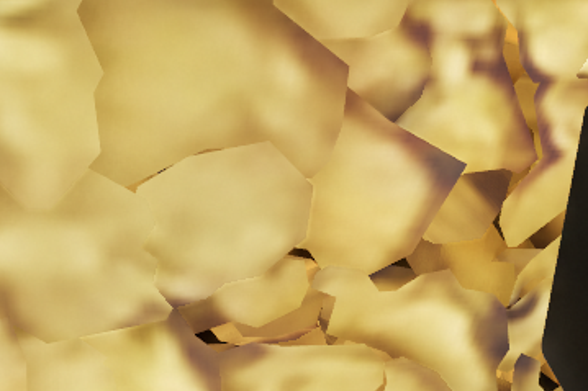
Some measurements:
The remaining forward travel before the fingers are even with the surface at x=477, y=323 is 6 centimeters.
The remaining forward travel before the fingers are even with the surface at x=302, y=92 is 5 centimeters.
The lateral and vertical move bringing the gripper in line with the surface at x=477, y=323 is 5 centimeters to the right and 5 centimeters down.
